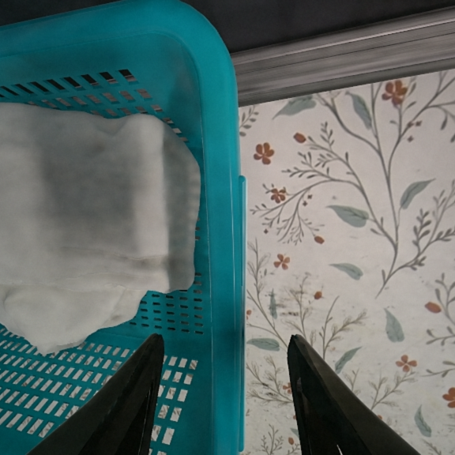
**Question:** Euclidean distance, fingertips → the spot at pixel (16, 293)?
**Answer:** 0.190 metres.

**Question:** Whether the teal plastic basket @ (122, 39) is to the gripper's right. (yes/no)
**Answer:** No.

**Question:** How far ahead of your fingertips is the teal plastic basket @ (122, 39), counting only the way the gripper faces?
**Answer:** 0.043 metres.

**Question:** how far forward along the gripper's pointing direction is the spot at pixel (169, 229) relative to the finger tips
**Answer:** 0.085 metres.

**Question:** side-to-side offset of the spot at pixel (169, 229) from fingertips
**Answer:** 0.043 metres left.

